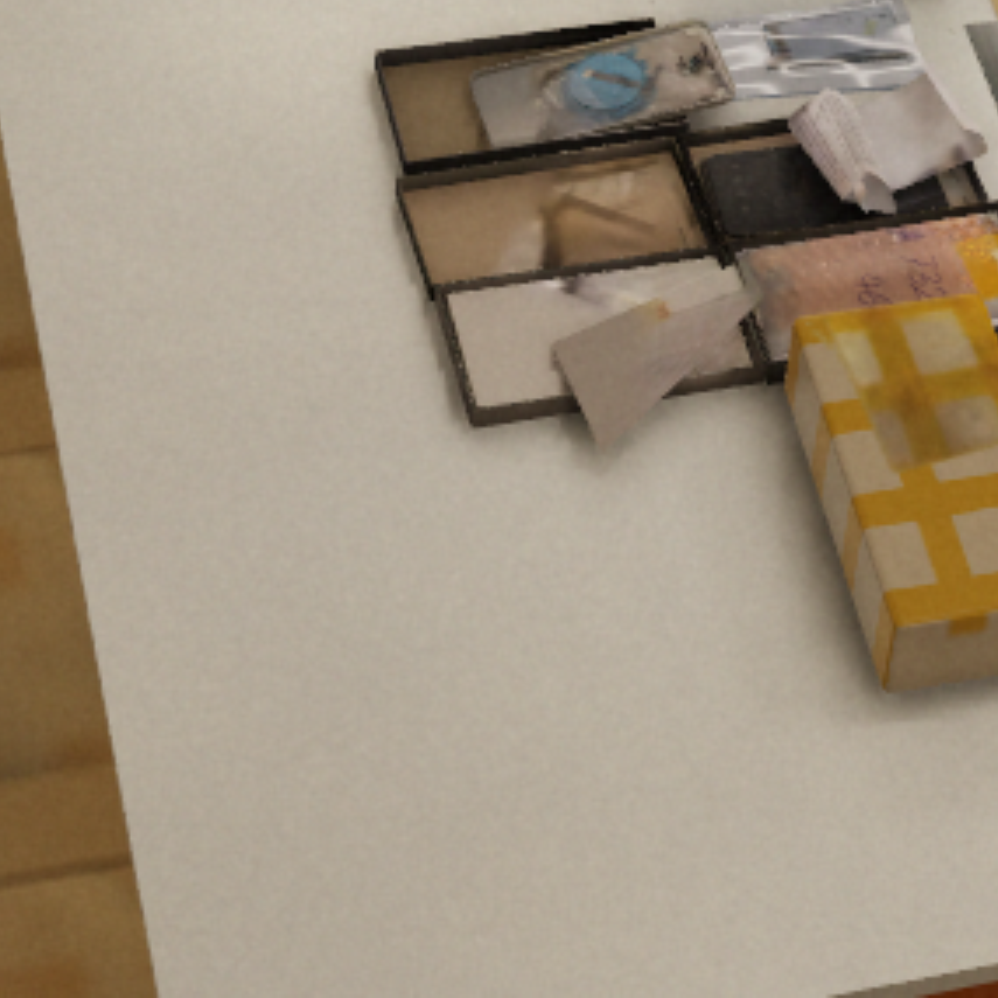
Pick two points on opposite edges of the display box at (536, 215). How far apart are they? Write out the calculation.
True size ≈ 17.7 cm
Endpoints: (409, 239), (692, 186)
Size in pixels = √((692 - 409)² + (239 - 186)²) = 288 px
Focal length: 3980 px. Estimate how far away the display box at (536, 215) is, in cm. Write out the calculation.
Distance = focal length × true size / size in pixels = 3980 × 17.7 / 288 = 244.6 cm
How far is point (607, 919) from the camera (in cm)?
208.0
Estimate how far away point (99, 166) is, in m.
2.396
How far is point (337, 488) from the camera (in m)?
2.252
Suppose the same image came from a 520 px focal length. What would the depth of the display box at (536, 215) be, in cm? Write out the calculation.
Distance = focal length × true size / size in pixels = 520 × 17.7 / 288 = 32.0 cm
